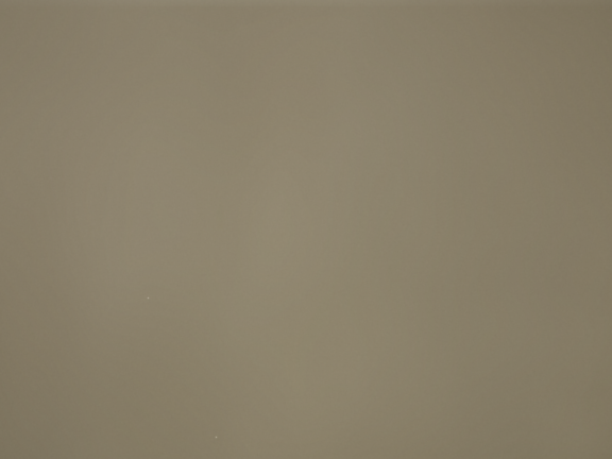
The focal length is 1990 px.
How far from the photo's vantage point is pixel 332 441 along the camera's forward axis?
2.450 ft

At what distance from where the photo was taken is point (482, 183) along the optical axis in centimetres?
72.1

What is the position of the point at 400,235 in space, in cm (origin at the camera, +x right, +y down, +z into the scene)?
(3.5, 0.2, 73.1)

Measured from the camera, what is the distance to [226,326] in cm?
75.3

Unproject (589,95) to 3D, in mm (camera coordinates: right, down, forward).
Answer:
(101, -48, 708)

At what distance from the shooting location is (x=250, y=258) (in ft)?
2.45

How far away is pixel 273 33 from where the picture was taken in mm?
735

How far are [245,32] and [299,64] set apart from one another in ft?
0.08

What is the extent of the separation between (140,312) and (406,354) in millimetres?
105

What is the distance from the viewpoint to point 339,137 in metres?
0.73

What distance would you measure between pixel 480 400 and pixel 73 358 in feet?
0.52

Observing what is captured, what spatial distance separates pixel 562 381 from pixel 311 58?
15.0cm

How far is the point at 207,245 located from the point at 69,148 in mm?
66

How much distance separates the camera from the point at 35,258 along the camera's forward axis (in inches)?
30.31

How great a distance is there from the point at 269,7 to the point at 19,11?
99mm

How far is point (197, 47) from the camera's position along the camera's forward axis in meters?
0.74

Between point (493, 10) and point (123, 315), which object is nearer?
point (493, 10)

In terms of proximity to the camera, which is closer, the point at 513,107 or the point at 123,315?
the point at 513,107

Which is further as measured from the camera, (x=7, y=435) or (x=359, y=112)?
(x=7, y=435)

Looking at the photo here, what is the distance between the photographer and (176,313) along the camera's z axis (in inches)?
29.81

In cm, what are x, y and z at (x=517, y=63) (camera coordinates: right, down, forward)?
(7.6, -6.0, 71.3)
